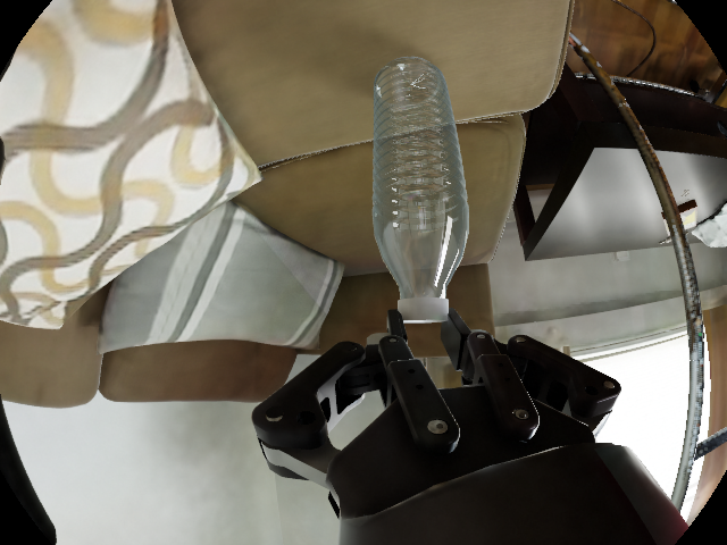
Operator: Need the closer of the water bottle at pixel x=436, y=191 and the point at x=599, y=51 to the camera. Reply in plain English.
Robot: Checking the water bottle at pixel x=436, y=191 against the point at x=599, y=51, the one with less depth is the water bottle at pixel x=436, y=191.
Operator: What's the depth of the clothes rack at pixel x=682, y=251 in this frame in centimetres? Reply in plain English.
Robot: The scene depth at the clothes rack at pixel x=682, y=251 is 18.1 centimeters.
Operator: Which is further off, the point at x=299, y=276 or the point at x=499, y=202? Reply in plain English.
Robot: Of the point at x=299, y=276 and the point at x=499, y=202, the one sitting further away is the point at x=299, y=276.
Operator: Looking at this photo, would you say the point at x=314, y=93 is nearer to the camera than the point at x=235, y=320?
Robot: Yes.
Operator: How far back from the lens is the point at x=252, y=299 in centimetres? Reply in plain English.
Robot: The scene depth at the point at x=252, y=299 is 58.2 centimeters.
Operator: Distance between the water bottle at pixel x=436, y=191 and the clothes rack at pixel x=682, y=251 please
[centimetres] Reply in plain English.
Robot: The straight-line distance between the water bottle at pixel x=436, y=191 and the clothes rack at pixel x=682, y=251 is 33.6 centimeters.
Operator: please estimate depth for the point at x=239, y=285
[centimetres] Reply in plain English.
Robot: The estimated depth of the point at x=239, y=285 from the camera is 52.3 centimeters.
